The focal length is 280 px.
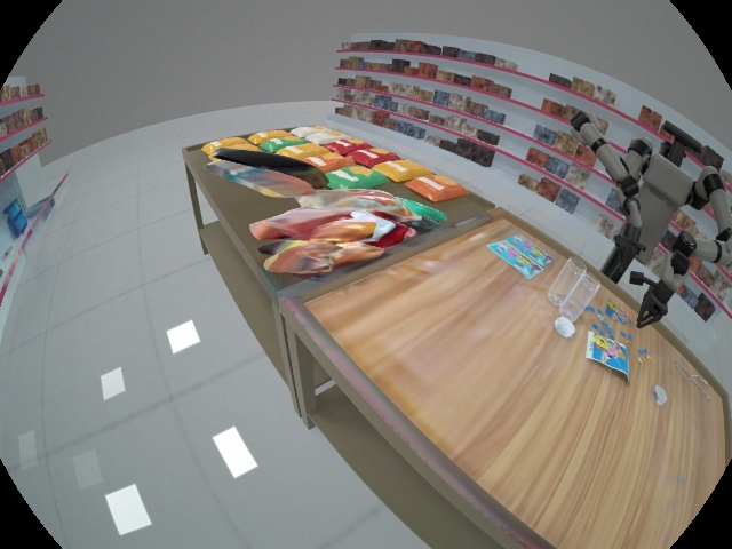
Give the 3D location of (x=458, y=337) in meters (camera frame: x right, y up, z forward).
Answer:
(0.170, -0.117, 0.493)

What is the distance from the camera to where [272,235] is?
0.622m

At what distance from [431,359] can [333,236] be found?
331mm

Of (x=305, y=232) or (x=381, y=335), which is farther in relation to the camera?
(x=305, y=232)

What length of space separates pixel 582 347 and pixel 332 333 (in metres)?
0.556

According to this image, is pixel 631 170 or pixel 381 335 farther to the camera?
pixel 631 170

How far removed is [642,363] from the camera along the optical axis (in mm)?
460

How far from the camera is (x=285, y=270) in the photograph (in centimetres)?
52.0

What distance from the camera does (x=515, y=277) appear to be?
66.2cm

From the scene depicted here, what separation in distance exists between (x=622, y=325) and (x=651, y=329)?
0.180 meters

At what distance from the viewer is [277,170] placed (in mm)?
698

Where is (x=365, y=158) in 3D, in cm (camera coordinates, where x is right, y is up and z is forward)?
(-0.2, 46.8, 107.1)

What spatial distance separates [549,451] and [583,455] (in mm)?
82

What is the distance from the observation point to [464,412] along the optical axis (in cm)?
37.9

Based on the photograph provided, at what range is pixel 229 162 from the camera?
2.193 ft

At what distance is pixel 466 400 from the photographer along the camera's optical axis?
0.395 metres
